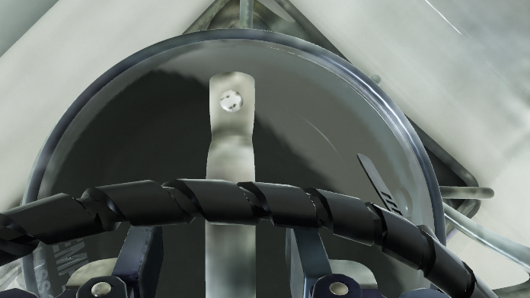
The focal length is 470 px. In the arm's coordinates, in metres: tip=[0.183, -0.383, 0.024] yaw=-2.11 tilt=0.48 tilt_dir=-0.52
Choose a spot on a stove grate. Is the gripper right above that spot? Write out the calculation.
Stove grate: pixel (202, 18)
Going straight down, the gripper lands at: (226, 222)
Offset right in the image: about -0.021 m
Offset up in the image: about 0.124 m
Image right, in the arm's axes = (cos(yaw), sin(yaw)) = (cos(-2.11), sin(-2.11)) = (-0.513, -0.858)
Image up, in the arm's axes = (-sin(yaw), cos(yaw)) = (0.858, -0.513)
Move = offset right * image right + offset up * image up = -0.021 * (-0.513, -0.858) + 0.124 * (0.858, -0.513) = (0.117, -0.046) m
New position = tip + move = (0.183, -0.383) + (0.117, -0.046) = (0.300, -0.429) m
Length of the move = sqrt(0.117^2 + (-0.046)^2) = 0.126 m
Lined up (within 0.02 m)? 0.126 >= 0.02, so no
